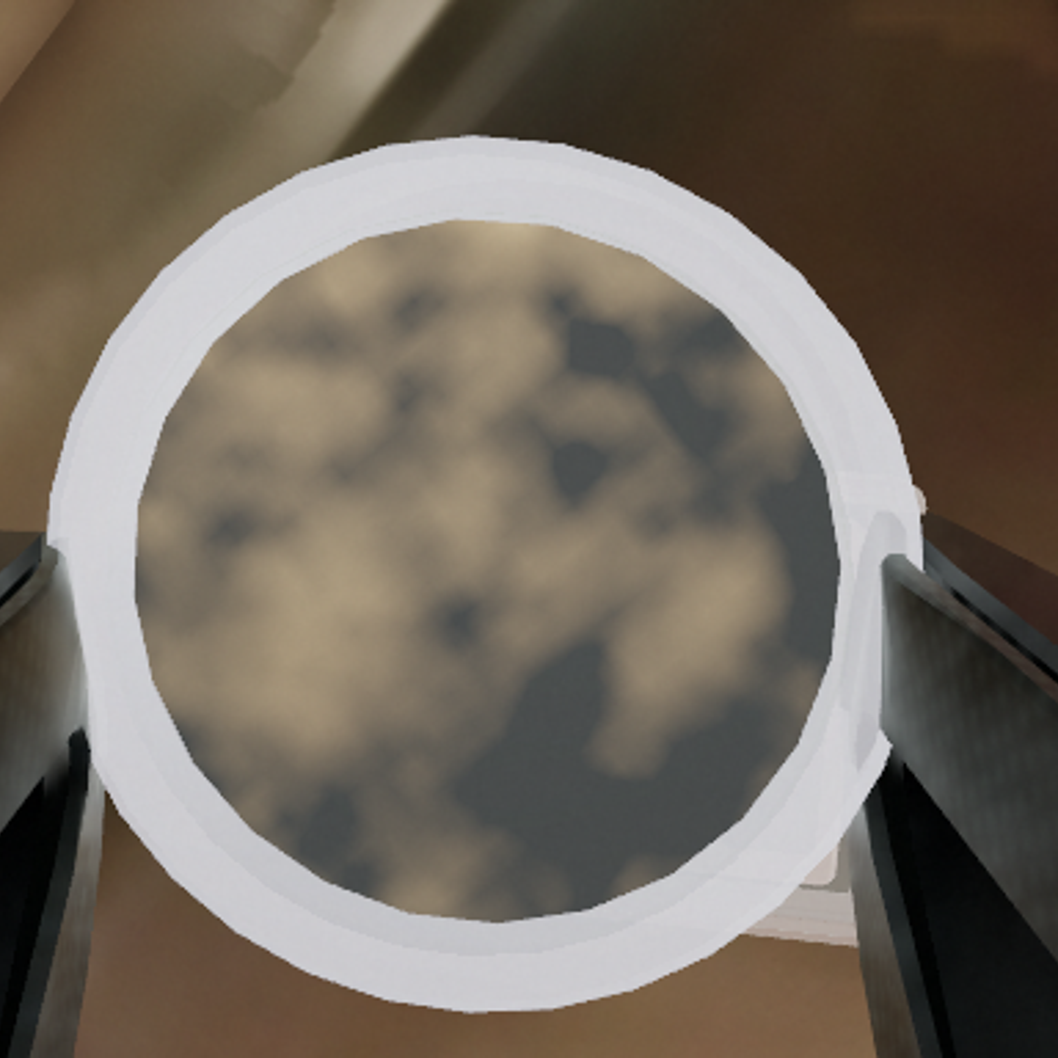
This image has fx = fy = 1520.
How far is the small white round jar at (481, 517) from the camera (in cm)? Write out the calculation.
Real span ≈ 4.4 cm
Opposite edges: (406, 143), (580, 1002)
Span in pixels = √((580 − 406)² + (1002 − 143)²) = 876 px
Depth = focal length × real span ÷ span in pixels = 1520 × 4.4 ÷ 876 = 7.6 cm
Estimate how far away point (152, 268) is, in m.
0.205
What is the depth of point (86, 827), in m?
0.080
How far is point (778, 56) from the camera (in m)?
0.191
